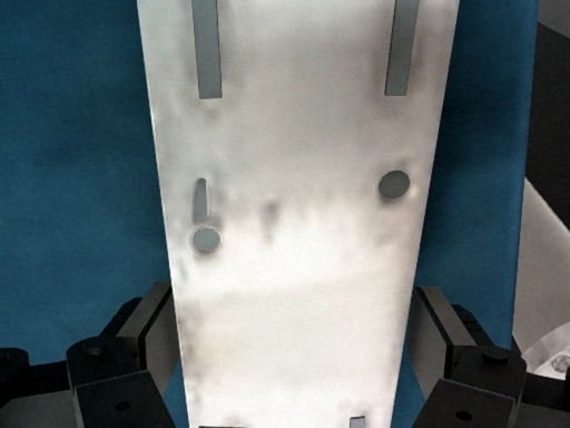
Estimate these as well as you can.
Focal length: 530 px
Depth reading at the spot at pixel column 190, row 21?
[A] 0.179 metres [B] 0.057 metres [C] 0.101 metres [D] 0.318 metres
[C] 0.101 metres
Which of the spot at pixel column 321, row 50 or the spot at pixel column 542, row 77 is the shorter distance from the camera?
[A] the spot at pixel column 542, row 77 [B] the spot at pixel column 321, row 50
[B] the spot at pixel column 321, row 50
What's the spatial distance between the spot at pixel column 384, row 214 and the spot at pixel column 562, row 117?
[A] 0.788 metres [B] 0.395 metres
[B] 0.395 metres
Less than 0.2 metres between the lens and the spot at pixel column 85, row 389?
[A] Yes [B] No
[A] Yes
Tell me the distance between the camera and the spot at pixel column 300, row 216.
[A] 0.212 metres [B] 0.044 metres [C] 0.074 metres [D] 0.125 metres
[D] 0.125 metres
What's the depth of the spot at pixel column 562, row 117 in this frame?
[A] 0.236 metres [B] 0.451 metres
[B] 0.451 metres
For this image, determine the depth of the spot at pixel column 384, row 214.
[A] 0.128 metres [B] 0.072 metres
[A] 0.128 metres
